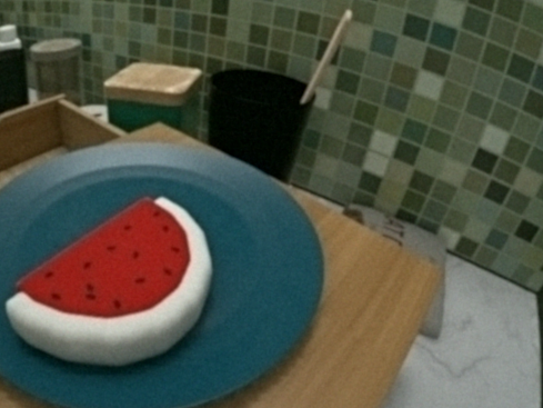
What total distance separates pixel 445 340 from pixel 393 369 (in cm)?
23.0

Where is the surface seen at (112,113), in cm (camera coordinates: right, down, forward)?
(-20.5, -11.9, 45.6)

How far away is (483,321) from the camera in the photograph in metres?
0.42

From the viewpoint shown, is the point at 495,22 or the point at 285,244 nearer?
the point at 285,244

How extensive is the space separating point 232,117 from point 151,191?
0.475ft

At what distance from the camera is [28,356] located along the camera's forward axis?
0.15 m

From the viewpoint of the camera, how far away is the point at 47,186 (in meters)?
0.27

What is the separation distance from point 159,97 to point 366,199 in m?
0.32

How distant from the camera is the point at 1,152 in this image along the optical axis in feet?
1.43

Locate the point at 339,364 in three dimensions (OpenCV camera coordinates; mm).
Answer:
(41, 92, 205)

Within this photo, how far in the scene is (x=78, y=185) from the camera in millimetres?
287

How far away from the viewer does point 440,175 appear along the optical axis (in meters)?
0.48

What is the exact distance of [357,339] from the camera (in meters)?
0.22

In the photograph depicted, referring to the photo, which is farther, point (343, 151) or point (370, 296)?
point (343, 151)

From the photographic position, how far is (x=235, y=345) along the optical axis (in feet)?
0.63

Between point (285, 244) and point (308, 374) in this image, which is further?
point (285, 244)

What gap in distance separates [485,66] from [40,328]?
490mm
